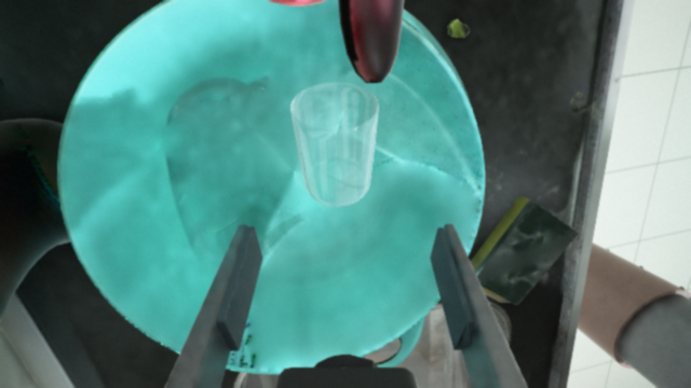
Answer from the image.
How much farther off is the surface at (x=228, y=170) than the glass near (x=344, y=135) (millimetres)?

Looks like 65 mm.

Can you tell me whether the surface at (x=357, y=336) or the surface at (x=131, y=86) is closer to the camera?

The surface at (x=131, y=86).

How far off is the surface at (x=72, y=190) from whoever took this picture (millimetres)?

Estimated at 148 mm.

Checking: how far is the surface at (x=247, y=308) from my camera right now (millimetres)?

I'd say 123 mm.

